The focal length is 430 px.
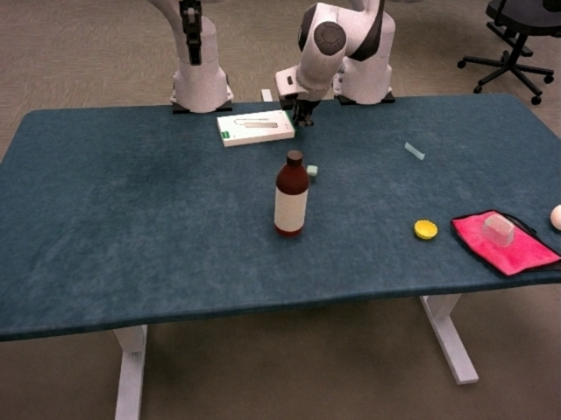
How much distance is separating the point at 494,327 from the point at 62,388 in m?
1.545

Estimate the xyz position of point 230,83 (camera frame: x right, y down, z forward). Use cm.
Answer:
(-32.9, -84.2, 284.9)

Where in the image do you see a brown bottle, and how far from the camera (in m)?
(286,205), 0.843 m

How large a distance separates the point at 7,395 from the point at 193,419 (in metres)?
0.609

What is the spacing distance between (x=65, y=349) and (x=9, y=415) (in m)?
0.241

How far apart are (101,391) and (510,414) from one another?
52.63 inches

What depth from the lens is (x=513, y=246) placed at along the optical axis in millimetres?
887

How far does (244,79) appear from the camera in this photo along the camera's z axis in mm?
2897

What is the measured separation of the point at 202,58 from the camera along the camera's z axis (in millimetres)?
1139

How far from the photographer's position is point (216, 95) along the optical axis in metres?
1.229

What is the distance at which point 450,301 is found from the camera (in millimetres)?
1532

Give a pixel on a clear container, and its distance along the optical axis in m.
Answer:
(499,233), 0.872 m

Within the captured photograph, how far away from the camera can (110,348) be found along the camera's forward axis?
1.505m

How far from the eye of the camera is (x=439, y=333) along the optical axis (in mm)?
1561

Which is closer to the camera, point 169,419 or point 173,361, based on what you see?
point 169,419

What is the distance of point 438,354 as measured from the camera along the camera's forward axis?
1534mm

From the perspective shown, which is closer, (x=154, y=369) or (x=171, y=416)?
(x=171, y=416)

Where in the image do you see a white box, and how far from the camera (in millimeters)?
[276,127], 1171 millimeters

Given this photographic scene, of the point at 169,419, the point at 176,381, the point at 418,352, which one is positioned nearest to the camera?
the point at 169,419

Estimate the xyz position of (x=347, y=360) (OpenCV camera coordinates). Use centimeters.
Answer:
(23.5, 53.1, 150.5)

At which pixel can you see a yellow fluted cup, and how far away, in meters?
[427,227], 0.942 meters
